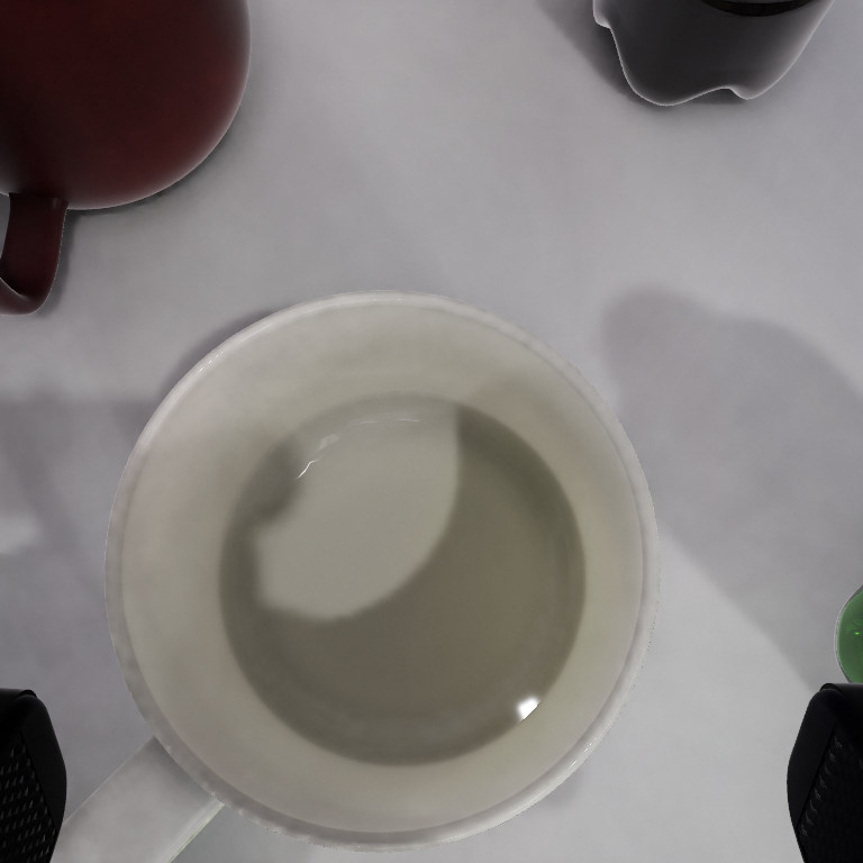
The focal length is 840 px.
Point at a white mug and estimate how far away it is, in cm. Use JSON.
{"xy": [384, 654], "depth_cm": 18.9}
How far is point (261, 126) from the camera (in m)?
0.236
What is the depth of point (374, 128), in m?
0.235
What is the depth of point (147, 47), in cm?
17.6
